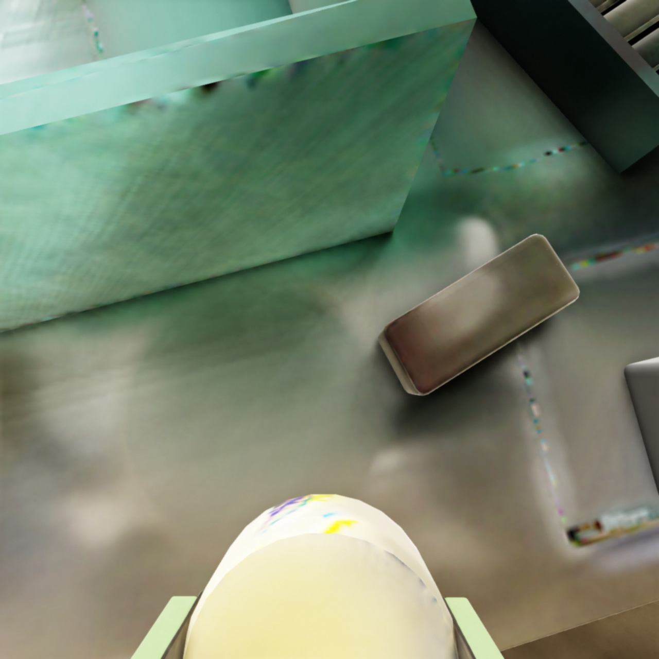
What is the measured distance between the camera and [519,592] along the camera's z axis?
0.595 ft

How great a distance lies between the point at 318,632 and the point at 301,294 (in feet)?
0.448

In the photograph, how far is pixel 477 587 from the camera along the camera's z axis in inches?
7.16

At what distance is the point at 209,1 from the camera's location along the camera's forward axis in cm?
21.7

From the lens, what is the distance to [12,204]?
4.13 inches

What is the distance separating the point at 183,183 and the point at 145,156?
0.62 inches

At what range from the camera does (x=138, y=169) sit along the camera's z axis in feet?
0.343

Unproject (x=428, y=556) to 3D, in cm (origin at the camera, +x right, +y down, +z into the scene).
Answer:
(4.4, 10.1, 18.4)

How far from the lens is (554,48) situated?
0.193 metres

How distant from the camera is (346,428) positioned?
0.191 meters

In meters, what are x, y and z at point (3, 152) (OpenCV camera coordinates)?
(-0.069, -0.038, 0.087)

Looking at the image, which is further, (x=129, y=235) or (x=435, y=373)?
(x=435, y=373)

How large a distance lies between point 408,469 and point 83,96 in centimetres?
17.6

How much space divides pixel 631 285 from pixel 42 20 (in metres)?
0.329

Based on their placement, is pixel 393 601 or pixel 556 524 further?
pixel 556 524

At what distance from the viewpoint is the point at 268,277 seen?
0.201 meters

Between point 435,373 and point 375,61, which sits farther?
point 435,373

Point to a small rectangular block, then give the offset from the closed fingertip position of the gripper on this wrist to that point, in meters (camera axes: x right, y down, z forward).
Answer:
(519, 283), offset (0.082, -0.103, 0.058)
